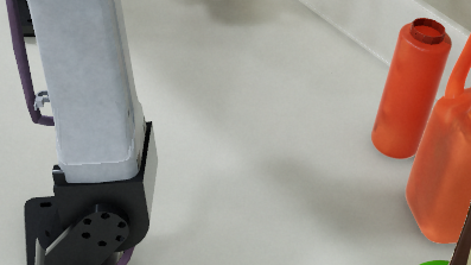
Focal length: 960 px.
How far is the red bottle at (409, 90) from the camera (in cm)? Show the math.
Physical size ≈ 15.2 cm
Edges: (390, 156), (431, 19)
Apparent size = √((431 - 390)² + (156 - 19)²) = 143 px
Distance from the camera = focal length · physical size / apparent size = 960 · 15.2 / 143 = 102.0 cm
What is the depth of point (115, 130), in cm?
64.8
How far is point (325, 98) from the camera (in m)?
1.064
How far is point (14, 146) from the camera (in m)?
0.902
